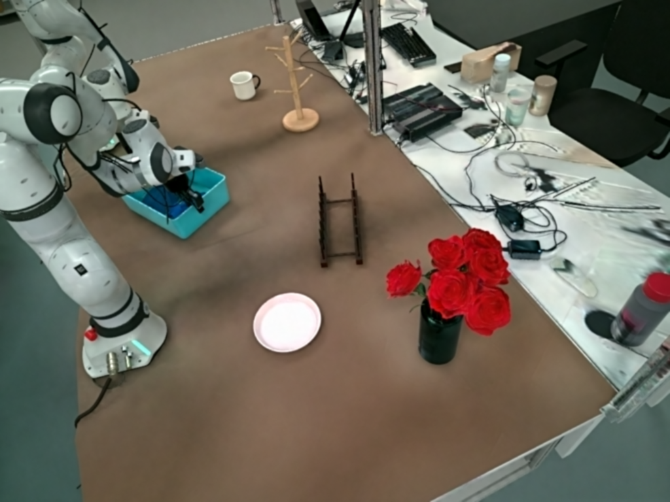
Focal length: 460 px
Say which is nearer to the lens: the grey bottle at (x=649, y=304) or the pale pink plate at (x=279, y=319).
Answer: The grey bottle
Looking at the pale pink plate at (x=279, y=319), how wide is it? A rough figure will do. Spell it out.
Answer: Eighteen centimetres
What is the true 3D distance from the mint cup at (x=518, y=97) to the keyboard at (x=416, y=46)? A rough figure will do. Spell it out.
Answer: Sixty-seven centimetres
